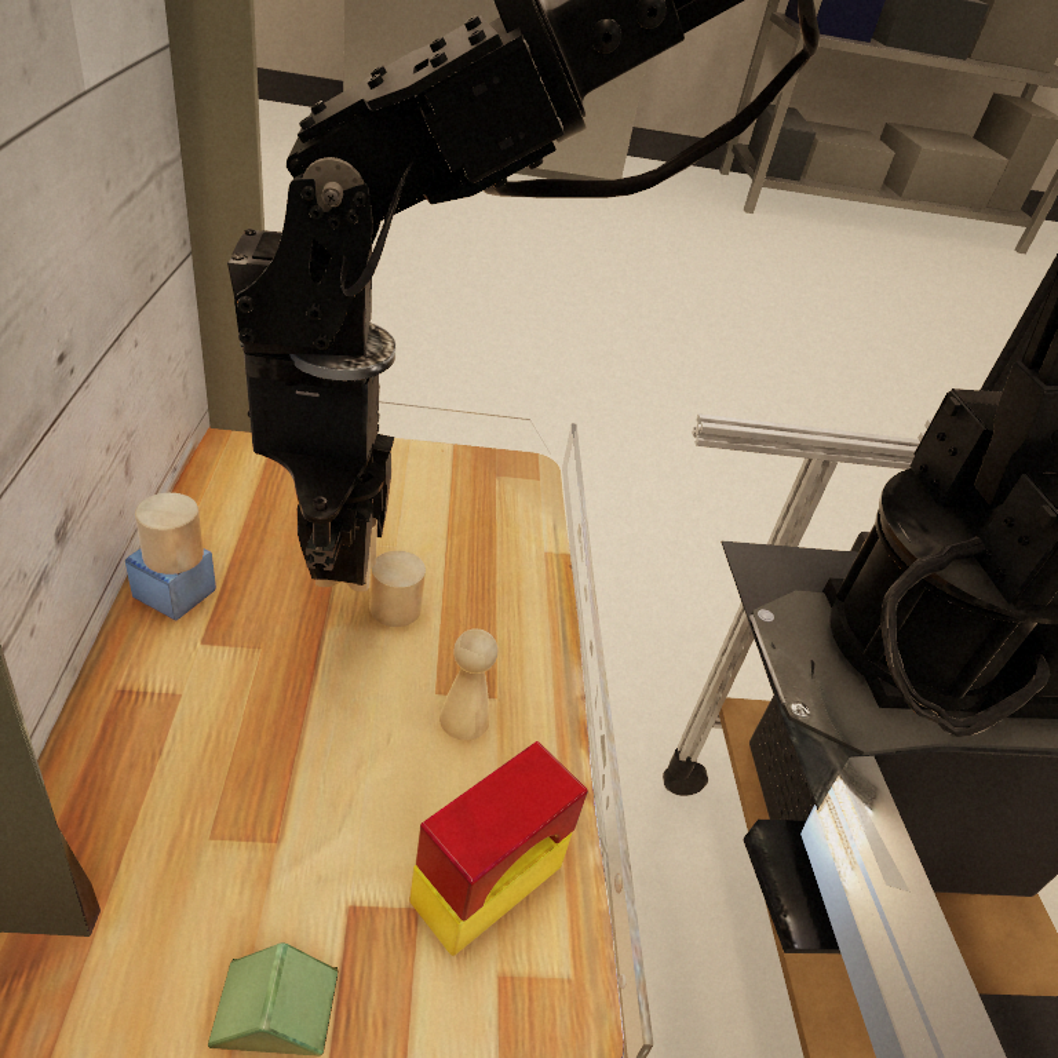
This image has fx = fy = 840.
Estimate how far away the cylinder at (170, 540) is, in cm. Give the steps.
Physical size: about 4.0 cm
Edges: (163, 493), (176, 572)
Size in pixels = sqrt((176 - 163)^2 + (572 - 493)^2) = 80 px
Depth = focal length * physical size / size in pixels = 840 * 4.0 / 80 = 42.0 cm
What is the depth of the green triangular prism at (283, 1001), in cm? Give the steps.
Physical size: about 4.1 cm
Edges: (222, 990), (331, 1010)
Size in pixels = sqrt((331 - 222)^2 + (1010 - 990)^2) = 111 px
Depth = focal length * physical size / size in pixels = 840 * 4.1 / 111 = 31.0 cm
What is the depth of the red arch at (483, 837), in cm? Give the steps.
Physical size: about 6.6 cm
Edges: (430, 882), (567, 768)
Size in pixels = sqrt((567 - 430)^2 + (882 - 768)^2) = 178 px
Depth = focal length * physical size / size in pixels = 840 * 6.6 / 178 = 31.1 cm
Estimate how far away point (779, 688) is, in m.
0.43
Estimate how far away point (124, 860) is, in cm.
33.8
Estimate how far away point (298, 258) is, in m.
0.28
